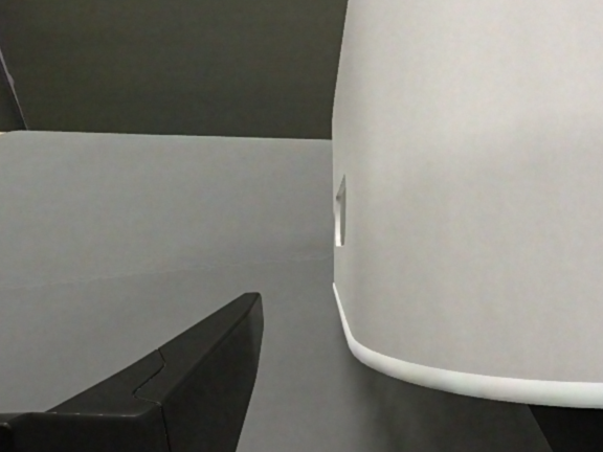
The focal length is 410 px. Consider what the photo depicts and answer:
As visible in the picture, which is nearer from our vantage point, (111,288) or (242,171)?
(111,288)

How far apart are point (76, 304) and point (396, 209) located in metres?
0.24

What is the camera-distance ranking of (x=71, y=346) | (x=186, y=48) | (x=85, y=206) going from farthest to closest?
(x=186, y=48) > (x=85, y=206) > (x=71, y=346)

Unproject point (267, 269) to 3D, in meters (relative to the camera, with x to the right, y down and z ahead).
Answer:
(-0.021, 0.028, 0.269)

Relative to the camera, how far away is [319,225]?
12.19 inches

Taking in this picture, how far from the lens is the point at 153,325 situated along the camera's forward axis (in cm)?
23.3

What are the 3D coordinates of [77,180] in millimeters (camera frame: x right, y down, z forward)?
(-208, -44, 404)

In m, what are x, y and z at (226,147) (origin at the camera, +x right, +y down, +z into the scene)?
(-0.081, -0.088, 0.461)

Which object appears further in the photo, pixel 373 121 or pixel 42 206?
pixel 42 206

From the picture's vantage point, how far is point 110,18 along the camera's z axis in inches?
46.25

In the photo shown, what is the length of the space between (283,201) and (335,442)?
0.21 m

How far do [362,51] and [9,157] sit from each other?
501 mm

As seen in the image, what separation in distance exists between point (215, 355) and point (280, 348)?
14.1cm

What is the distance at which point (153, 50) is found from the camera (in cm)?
119.3

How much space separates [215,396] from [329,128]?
1.15m

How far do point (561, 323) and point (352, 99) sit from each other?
0.06m

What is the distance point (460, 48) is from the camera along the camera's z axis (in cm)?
6.1

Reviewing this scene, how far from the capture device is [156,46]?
1.18m

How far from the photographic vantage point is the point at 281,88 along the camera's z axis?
115.7 cm

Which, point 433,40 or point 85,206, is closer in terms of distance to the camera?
point 433,40

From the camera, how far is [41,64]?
1308mm

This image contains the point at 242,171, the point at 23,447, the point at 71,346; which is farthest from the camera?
the point at 242,171

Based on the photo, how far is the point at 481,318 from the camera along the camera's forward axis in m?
0.06
